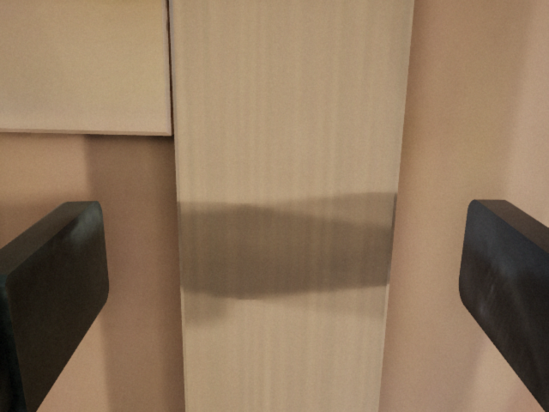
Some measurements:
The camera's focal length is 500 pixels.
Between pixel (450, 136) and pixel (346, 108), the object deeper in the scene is pixel (450, 136).
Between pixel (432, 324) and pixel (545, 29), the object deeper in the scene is pixel (432, 324).
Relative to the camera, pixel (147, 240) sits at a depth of 12.9cm.
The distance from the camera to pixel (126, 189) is 12.5cm.
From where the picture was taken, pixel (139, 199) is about 12.6cm away.
